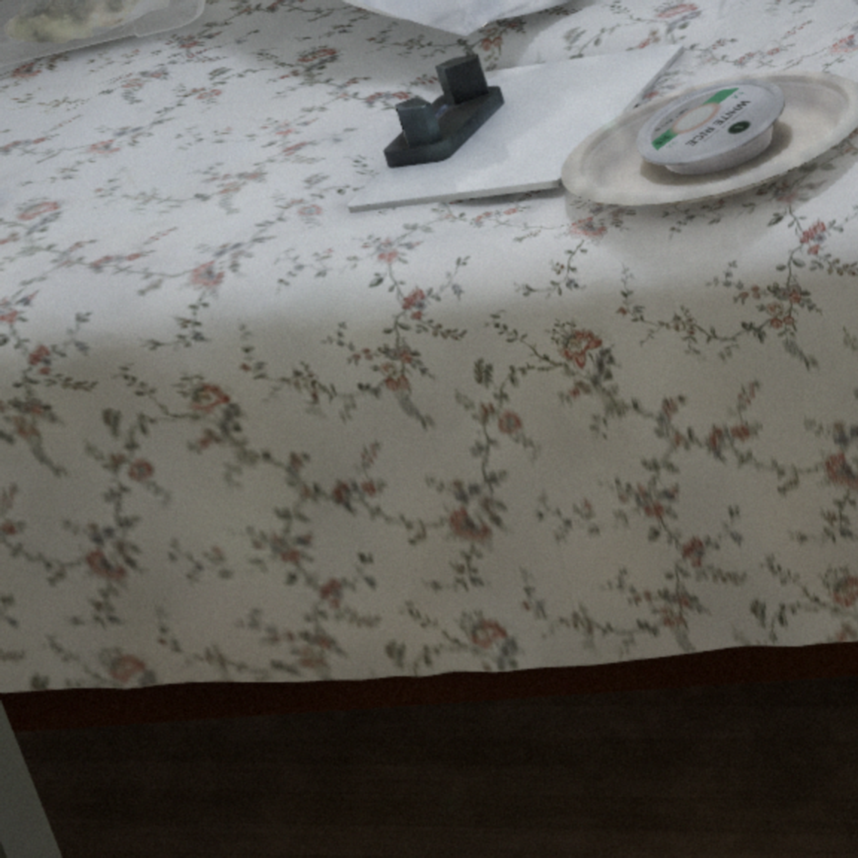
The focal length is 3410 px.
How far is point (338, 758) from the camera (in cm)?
358.9
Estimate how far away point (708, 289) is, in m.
2.661
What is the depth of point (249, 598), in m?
2.951
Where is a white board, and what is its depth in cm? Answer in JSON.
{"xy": [474, 145], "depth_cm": 292.2}
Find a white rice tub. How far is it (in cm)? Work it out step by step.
Position in the image: (705, 118)
Edges: (639, 153), (784, 104)
Size in the image = √((784 - 639)² + (153 - 104)²) = 153 px
Real size ≈ 12.3 cm
Depth = focal length · real size / size in the image = 3410 · 12.3 / 153 = 274.1 cm
